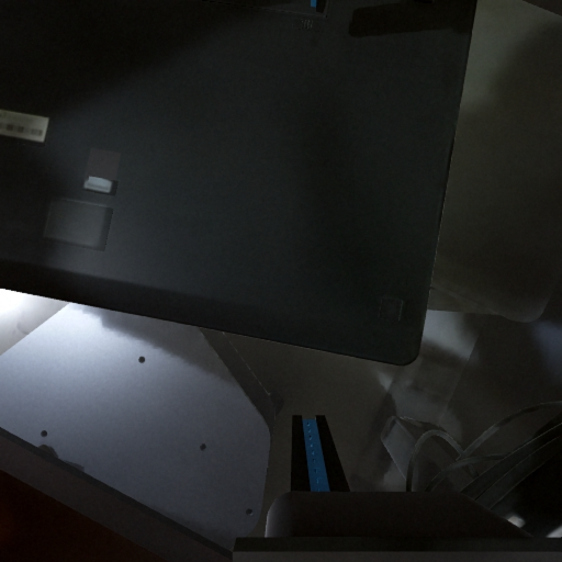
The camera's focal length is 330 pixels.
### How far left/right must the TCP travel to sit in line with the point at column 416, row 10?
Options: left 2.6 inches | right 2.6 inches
right 2.6 inches

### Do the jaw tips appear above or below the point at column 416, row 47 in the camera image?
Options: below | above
below

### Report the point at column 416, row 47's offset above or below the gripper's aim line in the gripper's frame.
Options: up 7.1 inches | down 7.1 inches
up 7.1 inches

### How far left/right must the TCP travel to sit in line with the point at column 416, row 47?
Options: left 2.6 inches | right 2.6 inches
right 2.6 inches

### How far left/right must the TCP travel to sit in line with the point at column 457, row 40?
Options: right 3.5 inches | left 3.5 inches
right 3.5 inches

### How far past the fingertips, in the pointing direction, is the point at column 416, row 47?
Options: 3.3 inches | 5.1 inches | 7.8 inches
3.3 inches

